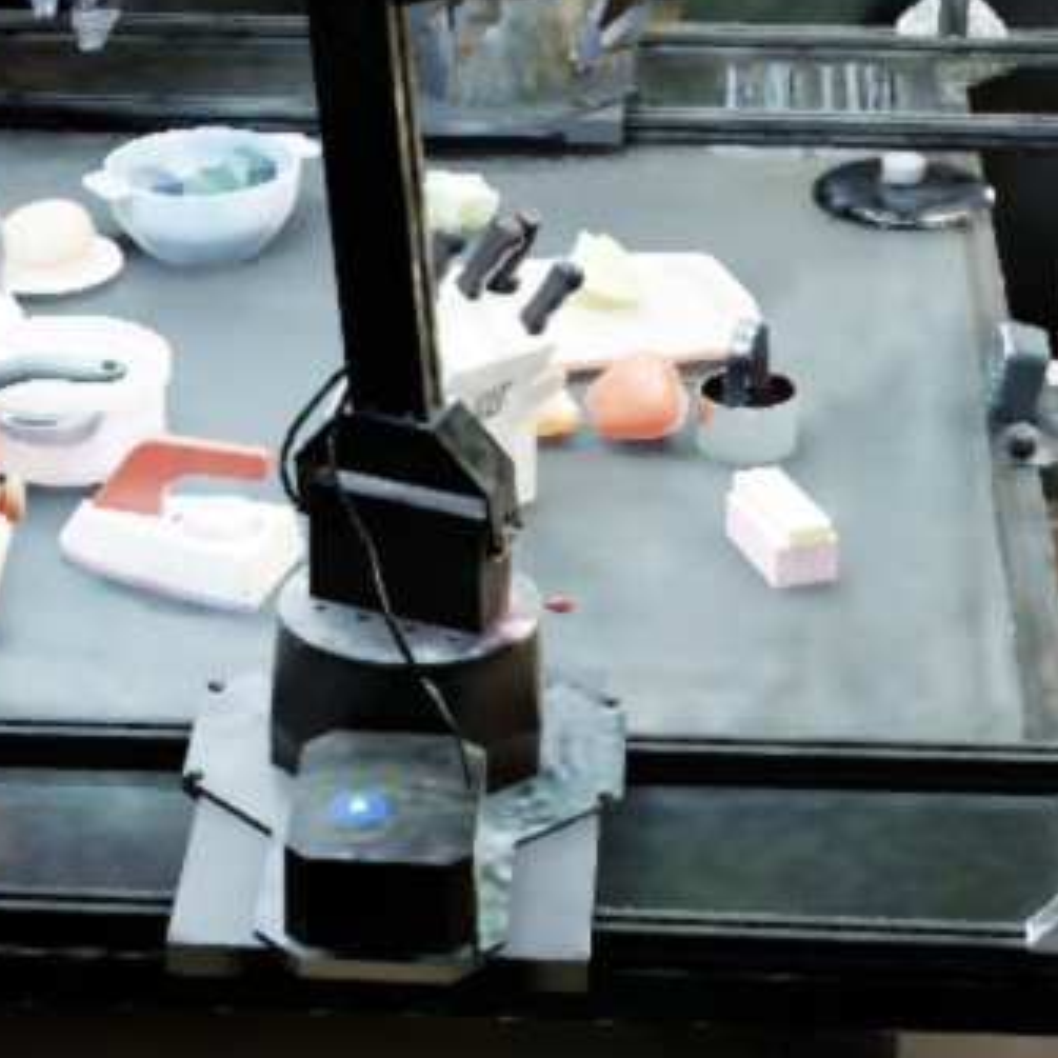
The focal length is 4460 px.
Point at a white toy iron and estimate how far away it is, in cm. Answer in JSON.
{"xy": [187, 538], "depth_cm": 232.3}
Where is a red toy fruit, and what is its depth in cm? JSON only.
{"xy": [639, 386], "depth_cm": 247.5}
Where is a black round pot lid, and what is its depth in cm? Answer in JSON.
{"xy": [952, 194], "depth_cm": 281.0}
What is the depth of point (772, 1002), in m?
1.982
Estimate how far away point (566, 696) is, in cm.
214.9
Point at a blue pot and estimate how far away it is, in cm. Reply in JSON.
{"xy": [247, 219], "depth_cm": 271.4}
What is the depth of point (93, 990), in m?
2.005
